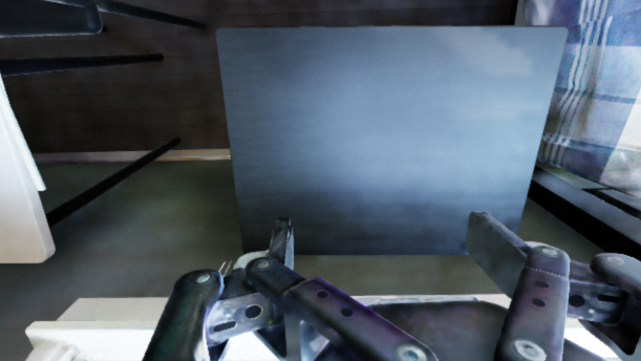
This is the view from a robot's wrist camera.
Prompt: Find how much deeper the spot at <175, 165> is than the spot at <348, 168> in this image. I need it in metres.
Response: roughly 0.570 m

Prompt: How far from the camera would you say the spot at <477, 46> is? I need it in metres.
Response: roughly 0.440 m

Prompt: Tell me the distance from the camera to the spot at <499, 89>. I need it in metres.
Response: roughly 0.462 m

Prompt: Compute the depth of the spot at <384, 118> in camera coordinates. I need it in metres.
Response: roughly 0.479 m

Prompt: How far from the camera would you say the spot at <208, 119> is? I need it in metres.
Response: roughly 1.152 m

Prompt: The spot at <29, 197> closer than 0.86 m to the lens?
Response: yes

Prompt: Determine the distance from the spot at <29, 197> to the spot at <348, 168>. I need it in metres.
Response: roughly 0.534 m

